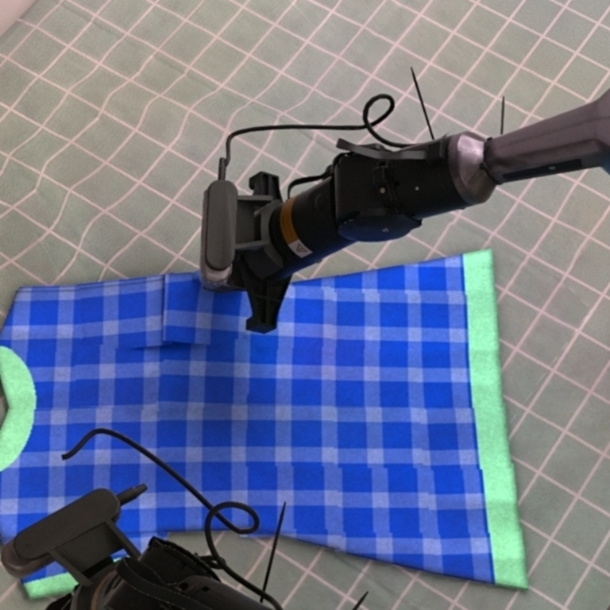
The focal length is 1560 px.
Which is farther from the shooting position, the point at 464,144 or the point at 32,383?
the point at 32,383

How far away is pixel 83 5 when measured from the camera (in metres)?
1.60

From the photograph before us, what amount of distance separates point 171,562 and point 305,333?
496mm

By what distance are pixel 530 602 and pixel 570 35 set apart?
60.8 cm

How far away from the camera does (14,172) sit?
1.50 meters

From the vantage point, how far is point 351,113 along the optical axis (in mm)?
1546

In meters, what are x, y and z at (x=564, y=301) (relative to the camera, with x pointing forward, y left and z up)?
(1.448, -0.241, 0.003)

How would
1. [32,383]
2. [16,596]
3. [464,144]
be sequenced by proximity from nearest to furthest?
[464,144]
[16,596]
[32,383]

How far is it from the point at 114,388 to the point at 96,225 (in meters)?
0.18

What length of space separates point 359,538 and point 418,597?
70mm

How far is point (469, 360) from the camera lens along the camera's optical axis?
1.41 metres

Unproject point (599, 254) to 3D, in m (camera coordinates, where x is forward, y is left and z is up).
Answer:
(1.474, -0.278, 0.048)

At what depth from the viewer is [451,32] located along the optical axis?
159.8 centimetres

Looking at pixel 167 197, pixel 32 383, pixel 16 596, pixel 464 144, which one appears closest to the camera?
pixel 464 144

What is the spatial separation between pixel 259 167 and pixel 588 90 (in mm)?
344

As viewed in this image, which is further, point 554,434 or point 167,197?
point 167,197

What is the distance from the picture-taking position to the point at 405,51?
1585 millimetres

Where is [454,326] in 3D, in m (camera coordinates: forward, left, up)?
(1.427, -0.137, -0.020)

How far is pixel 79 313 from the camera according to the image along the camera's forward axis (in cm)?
142.0

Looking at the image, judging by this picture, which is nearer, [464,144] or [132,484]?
[464,144]

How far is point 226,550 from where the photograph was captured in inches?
52.12

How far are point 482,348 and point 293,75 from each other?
0.35 m

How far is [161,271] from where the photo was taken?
4.772 feet
